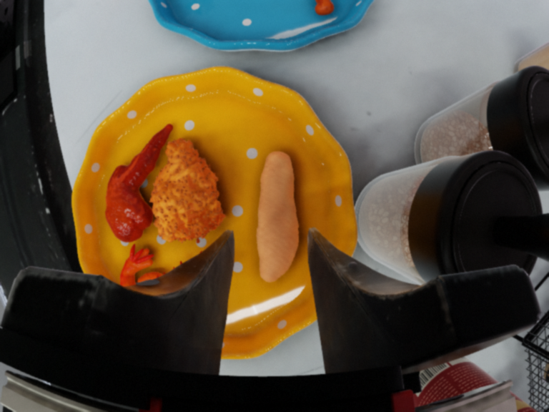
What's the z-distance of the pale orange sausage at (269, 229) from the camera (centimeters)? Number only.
17.0
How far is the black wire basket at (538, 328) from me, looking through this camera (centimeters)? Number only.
15.0
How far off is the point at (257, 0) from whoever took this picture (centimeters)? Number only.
18.1
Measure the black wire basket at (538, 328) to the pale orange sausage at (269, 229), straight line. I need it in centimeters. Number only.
24.3
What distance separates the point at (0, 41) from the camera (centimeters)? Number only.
17.2
